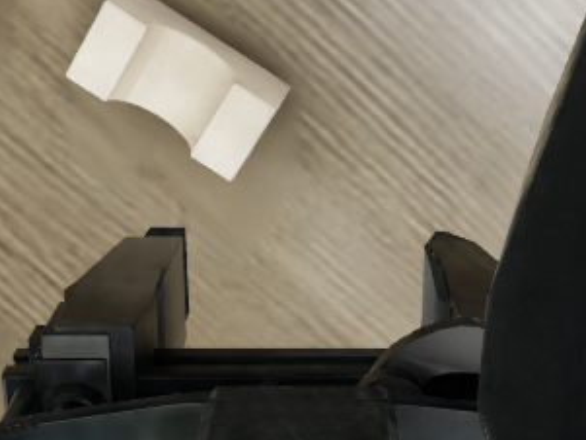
The z-distance from the camera to the wooden block @ (219, 80) is 12.4 inches.
From the lens, the spot at (228, 333) is about 14.6 inches away.
A string stretched from the wooden block @ (219, 80) to the spot at (427, 195) would measure 3.2 inches.
In camera coordinates, the spot at (446, 326) has a depth of 6.2 inches.
With the spot at (250, 121) set to zero depth, the spot at (366, 339) sits at 2.1 inches.
The distance from the camera to the spot at (228, 6) is 12.8 inches.
Looking at the spot at (427, 195) and the spot at (131, 291), the camera sits closer to the spot at (131, 291).
